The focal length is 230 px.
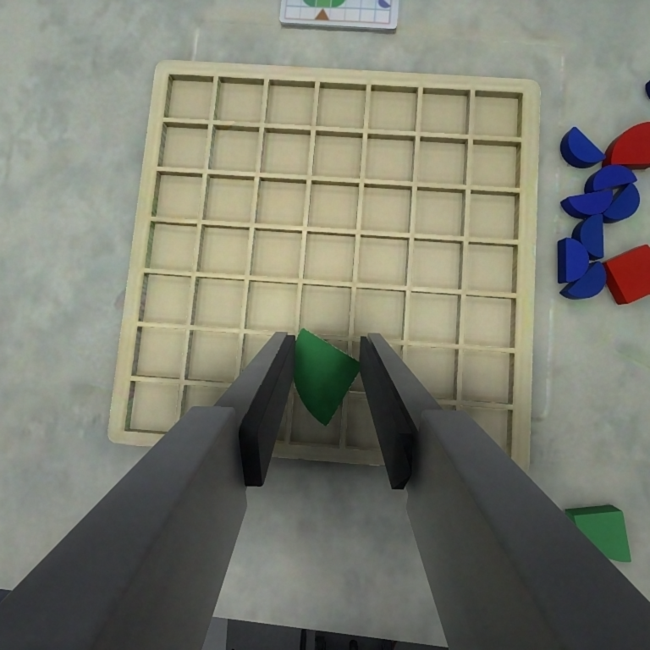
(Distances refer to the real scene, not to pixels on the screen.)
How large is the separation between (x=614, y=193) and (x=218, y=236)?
227 millimetres

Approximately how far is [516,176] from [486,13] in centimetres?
10.6

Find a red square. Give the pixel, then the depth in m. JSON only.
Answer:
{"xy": [625, 282], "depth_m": 0.121}

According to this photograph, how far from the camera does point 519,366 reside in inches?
4.63

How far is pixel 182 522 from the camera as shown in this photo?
0.072 ft

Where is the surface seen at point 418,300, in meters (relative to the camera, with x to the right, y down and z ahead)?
(0.051, -0.014, 0.124)

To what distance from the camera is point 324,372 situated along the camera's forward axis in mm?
78

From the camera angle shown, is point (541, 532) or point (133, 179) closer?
point (541, 532)

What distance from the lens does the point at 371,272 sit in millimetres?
125

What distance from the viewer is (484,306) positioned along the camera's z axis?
4.84 inches

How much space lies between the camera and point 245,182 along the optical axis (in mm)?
129

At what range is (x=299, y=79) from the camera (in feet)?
0.421

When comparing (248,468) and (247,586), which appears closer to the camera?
(248,468)

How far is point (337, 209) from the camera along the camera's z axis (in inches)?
5.01

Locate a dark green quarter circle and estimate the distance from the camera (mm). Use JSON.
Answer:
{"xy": [325, 390], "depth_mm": 77}

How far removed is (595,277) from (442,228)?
3.34 inches

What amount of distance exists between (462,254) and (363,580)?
18.1cm

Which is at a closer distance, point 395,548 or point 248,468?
point 248,468

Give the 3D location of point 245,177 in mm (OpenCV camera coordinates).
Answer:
(-44, -83, 127)

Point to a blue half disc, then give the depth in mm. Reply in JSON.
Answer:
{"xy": [589, 234], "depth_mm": 123}
